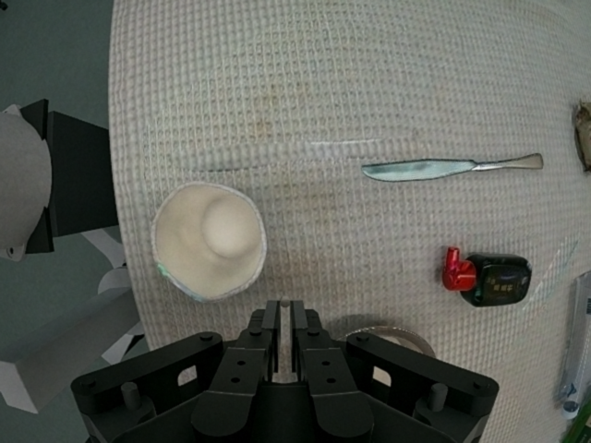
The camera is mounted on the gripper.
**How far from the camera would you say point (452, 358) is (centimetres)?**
27.8 centimetres or so.

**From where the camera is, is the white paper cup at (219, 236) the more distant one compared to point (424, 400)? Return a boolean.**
true

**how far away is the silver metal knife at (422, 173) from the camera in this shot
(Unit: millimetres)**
Its depth is about 258 millimetres.

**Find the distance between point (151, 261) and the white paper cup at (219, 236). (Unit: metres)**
Best guess: 0.072 metres.

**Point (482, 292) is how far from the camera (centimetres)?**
About 23.7 centimetres.

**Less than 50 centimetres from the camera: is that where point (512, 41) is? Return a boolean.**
true

